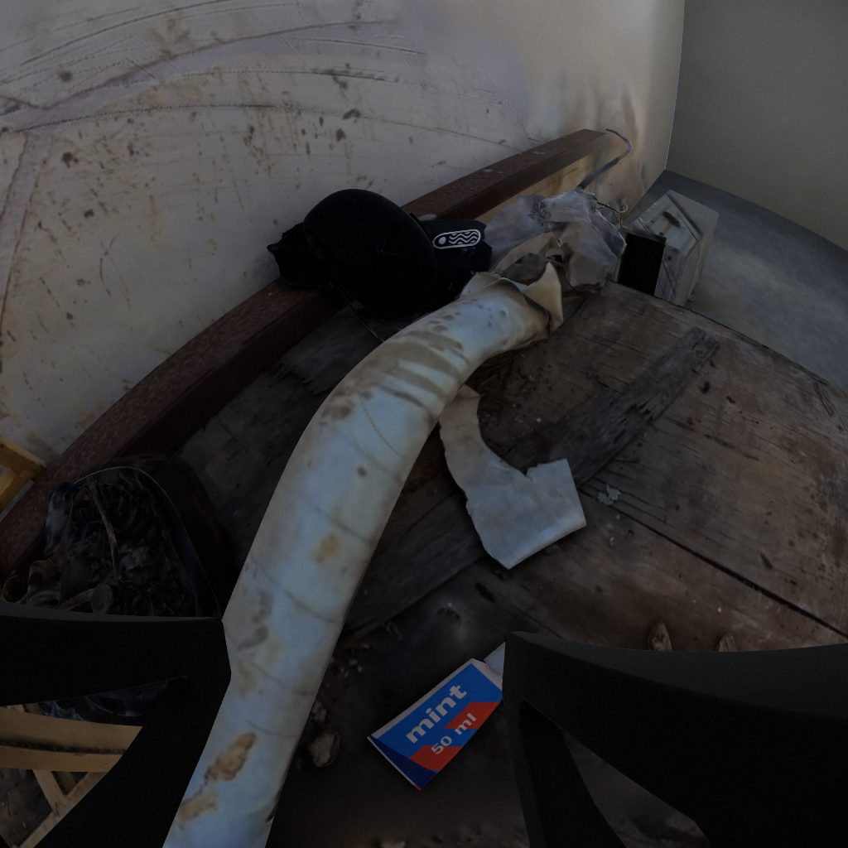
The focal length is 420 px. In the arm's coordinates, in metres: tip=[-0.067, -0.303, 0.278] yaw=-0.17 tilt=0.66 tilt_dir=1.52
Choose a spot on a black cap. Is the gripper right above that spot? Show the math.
Black cap: pixel (358, 223)
Spot straight below the gripper: (431, 694)
Offset right in the picture ≈ -0.071 m
Offset up in the picture ≈ 0.426 m
Picture right, in the arm's axes = (cos(yaw), sin(yaw)) = (cos(-0.17), sin(-0.17)) = (0.986, -0.169)
Picture up, in the arm's axes = (-sin(yaw), cos(yaw)) = (0.169, 0.986)
Move = offset right * picture right + offset up * picture up = -0.071 * (0.986, -0.169) + 0.426 * (0.169, 0.986) = (0.002, 0.432) m
Target = tip + move = (-0.067, -0.303) + (0.002, 0.432) = (-0.065, 0.129) m
Length of the move = sqrt(0.002^2 + 0.432^2) = 0.432 m
Lined up (within 0.02 m)? 0.432 >= 0.02, so no
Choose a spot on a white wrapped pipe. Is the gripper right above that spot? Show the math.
White wrapped pipe: pixel (363, 413)
Spot straight below the gripper: (431, 694)
Offset right in the picture ≈ -0.023 m
Offset up in the picture ≈ 0.119 m
Picture right, in the arm's axes = (cos(yaw), sin(yaw)) = (cos(-0.17), sin(-0.17)) = (0.986, -0.169)
Picture up, in the arm's axes = (-sin(yaw), cos(yaw)) = (0.169, 0.986)
Move = offset right * picture right + offset up * picture up = -0.023 * (0.986, -0.169) + 0.119 * (0.169, 0.986) = (-0.003, 0.121) m
Target = tip + move = (-0.067, -0.303) + (-0.003, 0.121) = (-0.070, -0.182) m
Length of the move = sqrt((-0.003)^2 + 0.121^2) = 0.121 m
Lined up (within 0.02 m)? 0.121 >= 0.02, so no
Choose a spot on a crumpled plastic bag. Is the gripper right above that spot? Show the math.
Crumpled plastic bag: pixel (578, 232)
Spot straight below the gripper: (431, 694)
Offset right in the picture ≈ 0.162 m
Offset up in the picture ≈ 0.388 m
Picture right, in the arm's axes = (cos(yaw), sin(yaw)) = (cos(-0.17), sin(-0.17)) = (0.986, -0.169)
Picture up, in the arm's axes = (-sin(yaw), cos(yaw)) = (0.169, 0.986)
Move = offset right * picture right + offset up * picture up = 0.162 * (0.986, -0.169) + 0.388 * (0.169, 0.986) = (0.225, 0.355) m
Target = tip + move = (-0.067, -0.303) + (0.225, 0.355) = (0.158, 0.052) m
Length of the move = sqrt(0.225^2 + 0.355^2) = 0.420 m
Lined up (within 0.02 m)? 0.420 >= 0.02, so no
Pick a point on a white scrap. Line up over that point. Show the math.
White scrap: pixel (532, 508)
Spot straight below the gripper: (431, 694)
Offset right in the picture ≈ 0.076 m
Offset up in the picture ≈ 0.135 m
Picture right, in the arm's axes = (cos(yaw), sin(yaw)) = (cos(-0.17), sin(-0.17)) = (0.986, -0.169)
Picture up, in the arm's axes = (-sin(yaw), cos(yaw)) = (0.169, 0.986)
Move = offset right * picture right + offset up * picture up = 0.076 * (0.986, -0.169) + 0.135 * (0.169, 0.986) = (0.098, 0.120) m
Target = tip + move = (-0.067, -0.303) + (0.098, 0.120) = (0.031, -0.183) m
Length of the move = sqrt(0.098^2 + 0.120^2) = 0.155 m
Lined up before moving (within 0.02 m)? 0.155 >= 0.02, so no
